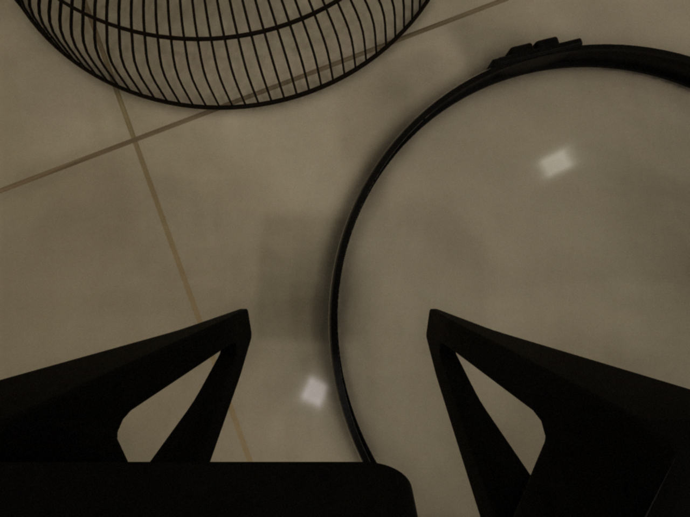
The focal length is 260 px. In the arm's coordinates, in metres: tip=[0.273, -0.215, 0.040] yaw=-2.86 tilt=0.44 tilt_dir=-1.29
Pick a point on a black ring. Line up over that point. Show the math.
Black ring: pixel (580, 57)
Going straight down, the gripper lands at: (340, 308)
Error right in the image: about 0.151 m
Error up in the image: about 0.157 m
Image right, in the arm's axes = (cos(yaw), sin(yaw)) = (cos(-2.86), sin(-2.86)) = (-0.961, -0.278)
Image up, in the arm's axes = (-sin(yaw), cos(yaw)) = (0.278, -0.961)
Move = error right * image right + error up * image up = 0.151 * (-0.961, -0.278) + 0.157 * (0.278, -0.961) = (-0.101, -0.193) m
Target = tip + move = (0.273, -0.215) + (-0.101, -0.193) = (0.172, -0.408) m
Distance to move = sqrt((-0.101)^2 + (-0.193)^2) = 0.218 m
Already lined up (within 0.02 m)? 0.218 >= 0.02, so no
